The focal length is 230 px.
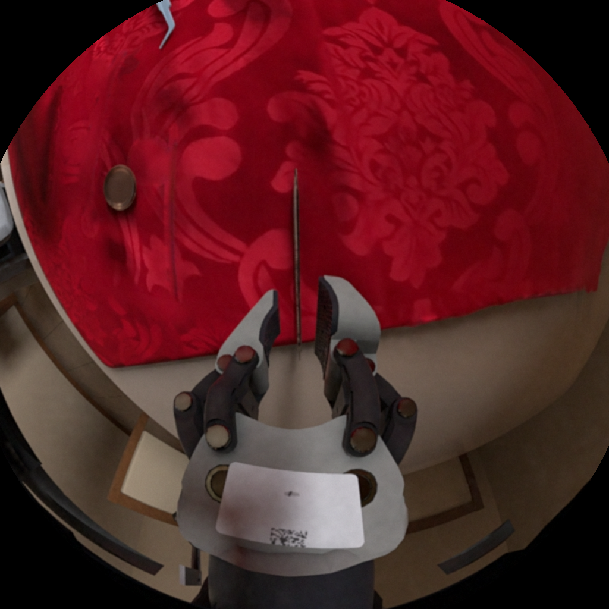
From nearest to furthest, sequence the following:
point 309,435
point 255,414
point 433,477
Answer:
point 309,435 < point 255,414 < point 433,477

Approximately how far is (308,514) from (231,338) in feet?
0.252

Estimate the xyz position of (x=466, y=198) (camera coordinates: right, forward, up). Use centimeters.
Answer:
(11.4, 12.3, 7.5)

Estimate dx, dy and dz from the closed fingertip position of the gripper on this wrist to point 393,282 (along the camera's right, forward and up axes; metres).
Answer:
(0.066, 0.022, 0.009)

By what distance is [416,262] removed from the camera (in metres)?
0.148

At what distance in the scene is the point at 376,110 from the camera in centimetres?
9.7

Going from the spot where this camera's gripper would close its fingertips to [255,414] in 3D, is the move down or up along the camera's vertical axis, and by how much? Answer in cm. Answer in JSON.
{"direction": "down", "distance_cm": 5.5}

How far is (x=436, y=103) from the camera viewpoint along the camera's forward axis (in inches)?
3.55

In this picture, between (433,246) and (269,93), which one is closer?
(269,93)

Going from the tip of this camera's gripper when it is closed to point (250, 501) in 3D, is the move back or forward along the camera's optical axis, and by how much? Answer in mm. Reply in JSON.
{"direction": "back", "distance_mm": 84}

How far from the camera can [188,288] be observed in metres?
0.163

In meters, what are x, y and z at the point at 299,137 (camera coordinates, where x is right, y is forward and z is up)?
(-0.003, 0.108, 0.095)

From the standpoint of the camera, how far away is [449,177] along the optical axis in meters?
0.118

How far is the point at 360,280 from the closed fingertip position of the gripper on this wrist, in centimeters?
4.8

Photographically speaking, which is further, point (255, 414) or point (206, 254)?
point (206, 254)

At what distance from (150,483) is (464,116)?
1313 mm

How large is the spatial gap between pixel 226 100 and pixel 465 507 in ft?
4.116

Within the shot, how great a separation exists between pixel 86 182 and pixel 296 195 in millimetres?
173

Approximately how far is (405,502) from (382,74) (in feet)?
3.866

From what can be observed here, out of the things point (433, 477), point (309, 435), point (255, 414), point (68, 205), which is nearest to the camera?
point (309, 435)

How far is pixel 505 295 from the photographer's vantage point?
154 millimetres

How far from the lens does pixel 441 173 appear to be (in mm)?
117

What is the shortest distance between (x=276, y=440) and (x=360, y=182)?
0.133 m

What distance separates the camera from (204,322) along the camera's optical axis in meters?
0.180

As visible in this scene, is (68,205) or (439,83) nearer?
(439,83)

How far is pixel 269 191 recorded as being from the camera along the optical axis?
0.128m

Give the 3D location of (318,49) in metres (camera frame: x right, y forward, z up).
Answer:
(0.008, 0.074, 0.148)
